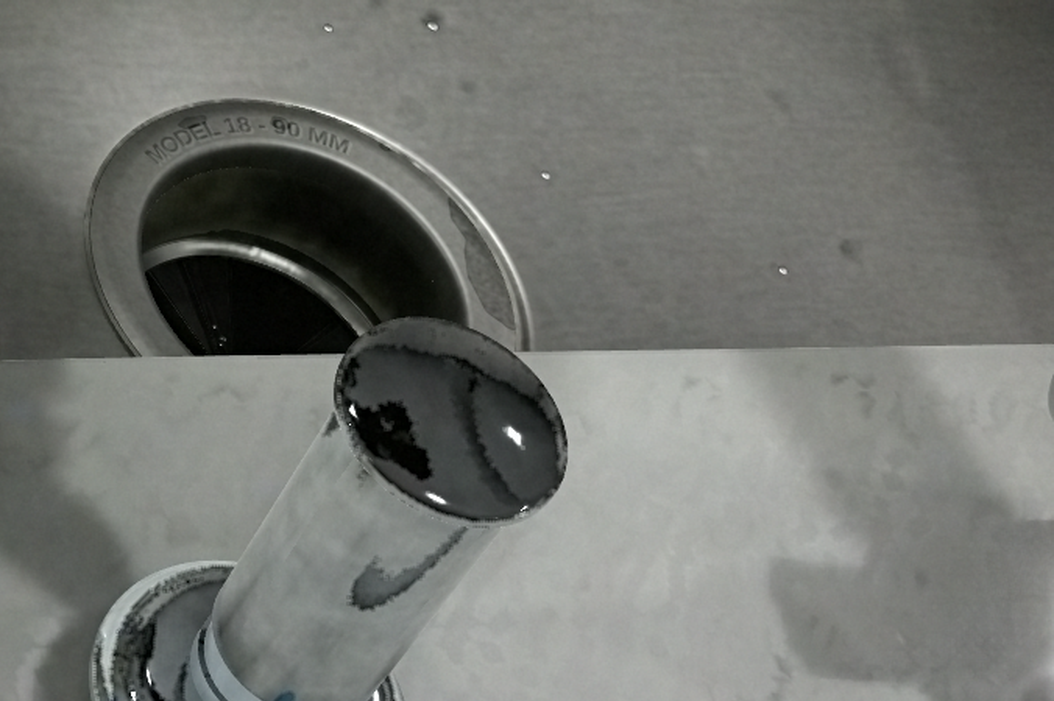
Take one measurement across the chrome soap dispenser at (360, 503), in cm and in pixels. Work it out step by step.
True size ≈ 3.1 cm
Edges: (305, 453), (455, 589)
Size in pixels = √((455 − 305)² + (589 − 453)²) = 202 px
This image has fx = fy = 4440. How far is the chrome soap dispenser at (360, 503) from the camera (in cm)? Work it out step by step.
Depth = focal length × true size / size in pixels = 4440 × 3.1 / 202 = 68.1 cm
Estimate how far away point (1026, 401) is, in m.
0.833
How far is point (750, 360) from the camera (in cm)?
80.9
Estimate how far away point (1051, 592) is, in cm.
80.5
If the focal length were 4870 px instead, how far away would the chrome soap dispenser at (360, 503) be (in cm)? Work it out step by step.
Depth = focal length × true size / size in pixels = 4870 × 3.1 / 202 = 74.7 cm
